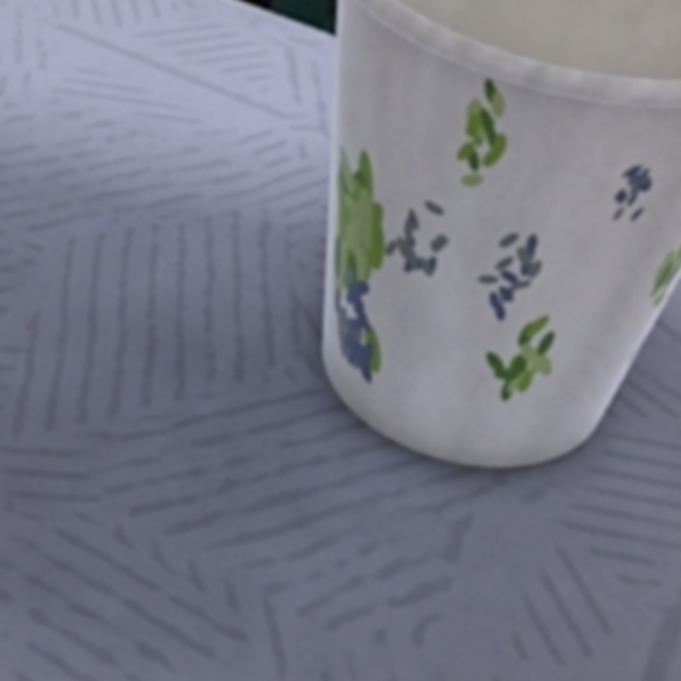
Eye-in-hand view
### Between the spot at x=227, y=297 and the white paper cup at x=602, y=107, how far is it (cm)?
9.7

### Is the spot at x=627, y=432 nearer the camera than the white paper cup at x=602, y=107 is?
Nope.

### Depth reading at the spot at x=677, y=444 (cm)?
26.4

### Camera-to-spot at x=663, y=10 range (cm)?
25.3

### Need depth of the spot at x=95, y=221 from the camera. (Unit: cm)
28.5

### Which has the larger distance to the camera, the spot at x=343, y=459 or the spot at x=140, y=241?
spot at x=140, y=241

